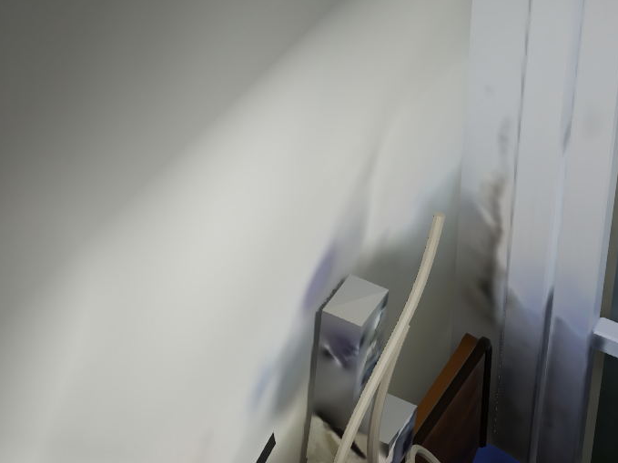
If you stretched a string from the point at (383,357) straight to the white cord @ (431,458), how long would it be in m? 0.22 m.
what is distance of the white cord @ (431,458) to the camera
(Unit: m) 2.06 m.
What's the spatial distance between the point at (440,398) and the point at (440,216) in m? 0.31 m.
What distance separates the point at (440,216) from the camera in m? 1.85 m.
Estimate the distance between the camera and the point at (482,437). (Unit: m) 2.28 m.
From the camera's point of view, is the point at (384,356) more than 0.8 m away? Yes.
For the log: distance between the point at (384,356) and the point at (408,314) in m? 0.03 m.
